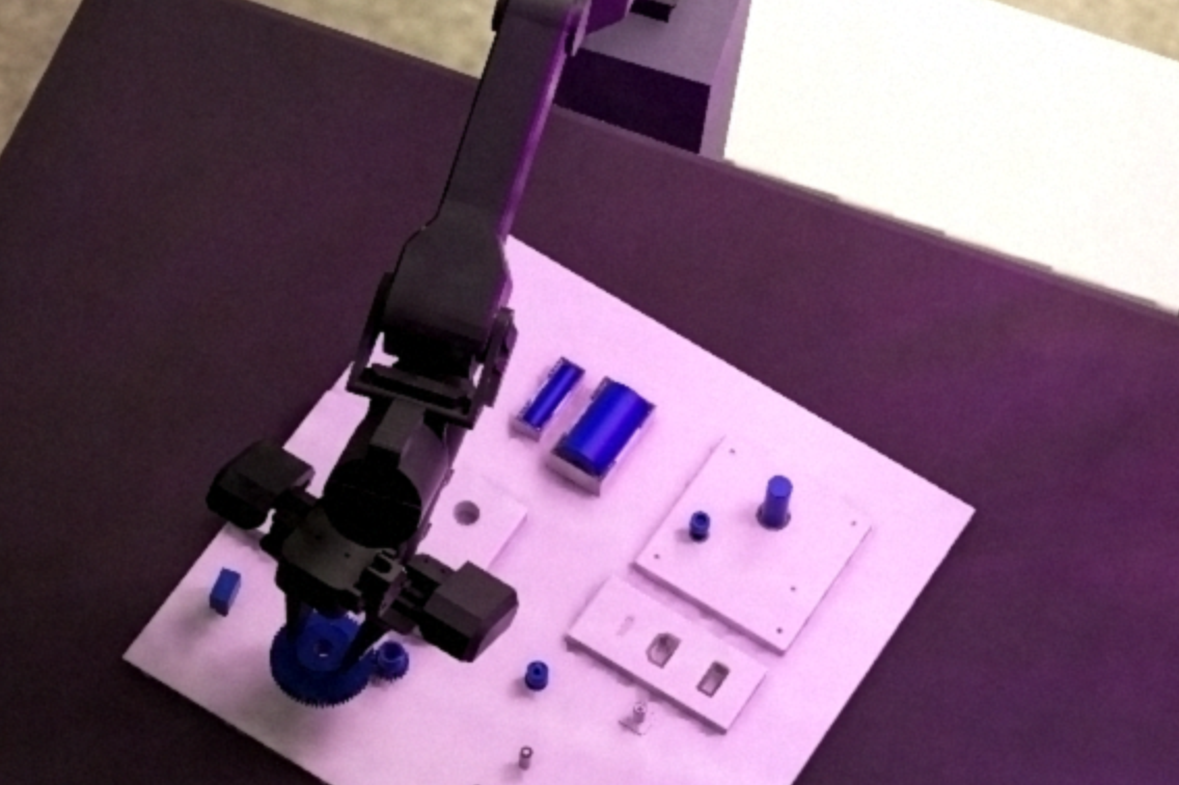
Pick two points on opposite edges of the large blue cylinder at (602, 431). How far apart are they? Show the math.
Real size ≈ 6.0 cm
Edges: (578, 464), (634, 390)
Size in pixels = √((634 − 578)² + (464 − 390)²) = 93 px
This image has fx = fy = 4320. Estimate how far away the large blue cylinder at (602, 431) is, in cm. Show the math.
Distance from the camera = focal length × real size ÷ size in pixels = 4320 × 6.0 ÷ 93 = 278.7 cm
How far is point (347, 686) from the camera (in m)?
2.590
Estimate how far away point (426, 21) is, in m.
3.878
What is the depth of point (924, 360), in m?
2.811
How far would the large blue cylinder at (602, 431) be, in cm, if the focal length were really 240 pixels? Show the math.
Distance from the camera = focal length × real size ÷ size in pixels = 240 × 6.0 ÷ 93 = 15.5 cm
